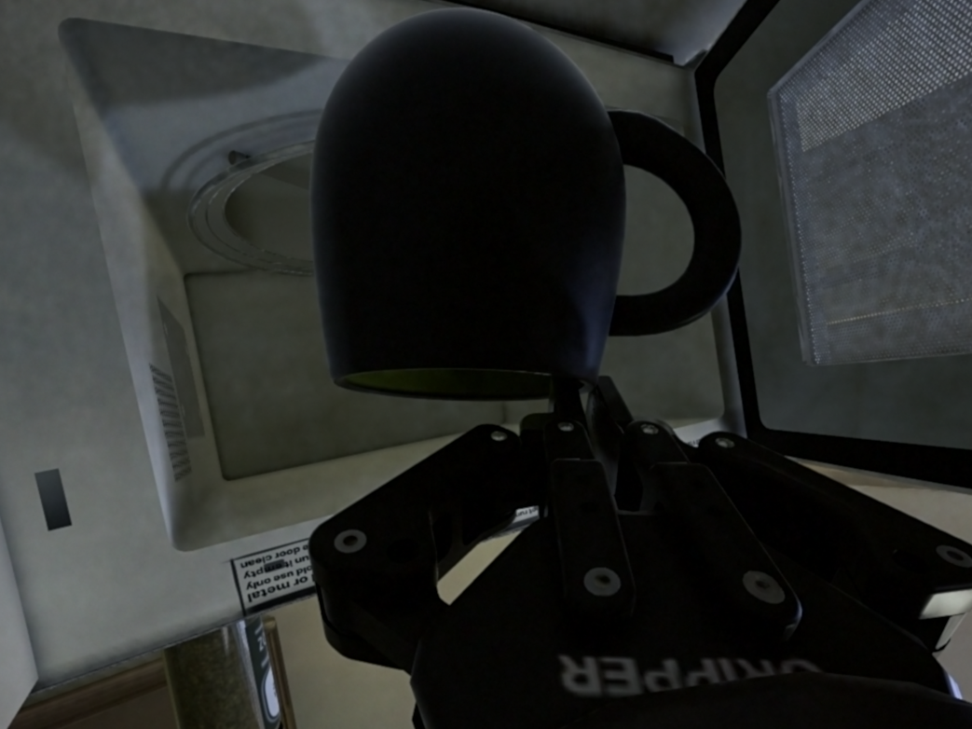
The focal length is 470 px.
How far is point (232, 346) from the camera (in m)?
0.499
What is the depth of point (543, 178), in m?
0.119
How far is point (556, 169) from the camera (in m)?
0.120
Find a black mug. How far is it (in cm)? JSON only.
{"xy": [457, 186], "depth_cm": 11.5}
